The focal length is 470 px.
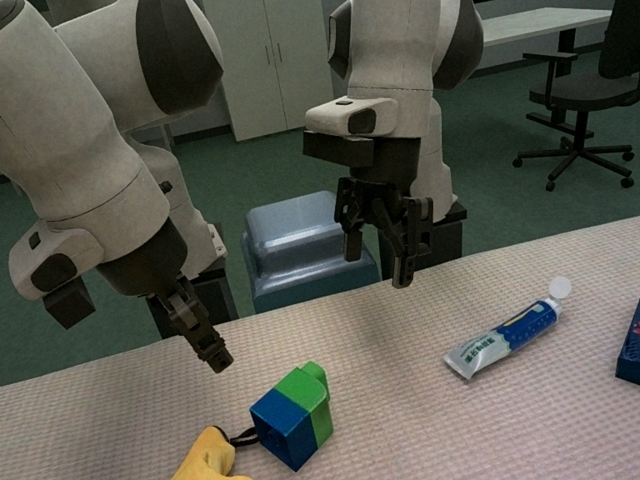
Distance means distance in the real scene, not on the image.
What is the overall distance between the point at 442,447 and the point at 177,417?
1.115 ft

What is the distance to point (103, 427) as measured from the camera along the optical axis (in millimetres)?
627

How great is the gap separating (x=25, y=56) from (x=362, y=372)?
1.711 feet

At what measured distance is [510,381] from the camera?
595 millimetres

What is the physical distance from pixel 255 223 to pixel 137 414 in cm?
48.0

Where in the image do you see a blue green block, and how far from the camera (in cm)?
[294,438], 51.1 cm

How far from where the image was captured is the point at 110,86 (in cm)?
37.0

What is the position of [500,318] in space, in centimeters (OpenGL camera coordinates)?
(26.6, -11.6, -69.2)

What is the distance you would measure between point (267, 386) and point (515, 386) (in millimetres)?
323

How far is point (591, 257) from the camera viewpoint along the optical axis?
2.581ft

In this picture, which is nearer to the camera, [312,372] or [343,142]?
[343,142]

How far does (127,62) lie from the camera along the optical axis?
0.36 meters

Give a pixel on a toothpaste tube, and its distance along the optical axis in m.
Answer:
(535, 318), 0.636 m

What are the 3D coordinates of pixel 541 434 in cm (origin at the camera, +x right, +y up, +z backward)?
(24.9, -21.9, -52.7)

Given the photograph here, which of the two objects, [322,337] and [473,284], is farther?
[473,284]

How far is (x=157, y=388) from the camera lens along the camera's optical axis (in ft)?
2.21

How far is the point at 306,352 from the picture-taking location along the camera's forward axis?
0.69 metres

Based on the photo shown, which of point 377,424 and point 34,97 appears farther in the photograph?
point 377,424

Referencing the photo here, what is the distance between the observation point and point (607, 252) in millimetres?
792
